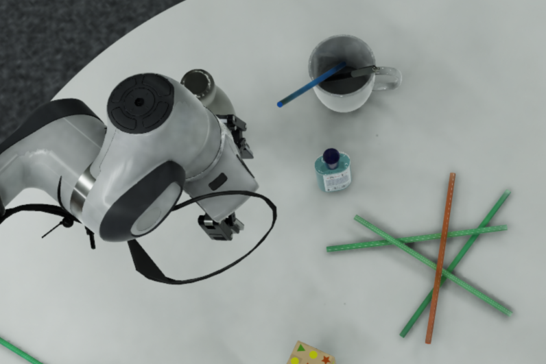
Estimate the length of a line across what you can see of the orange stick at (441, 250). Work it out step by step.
Actual span ≈ 24.6 cm
Endpoints: (428, 344), (453, 172)
Span in the image = √((453 - 428)² + (344 - 172)²) = 174 px
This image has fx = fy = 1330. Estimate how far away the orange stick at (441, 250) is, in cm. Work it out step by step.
Distance = focal length × actual span / span in the image = 1330 × 24.6 / 174 = 188.0 cm
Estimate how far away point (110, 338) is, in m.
1.88
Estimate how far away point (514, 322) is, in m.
1.80
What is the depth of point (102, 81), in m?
1.99
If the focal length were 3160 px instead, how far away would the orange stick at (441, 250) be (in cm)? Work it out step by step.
Distance = focal length × actual span / span in the image = 3160 × 24.6 / 174 = 446.8 cm
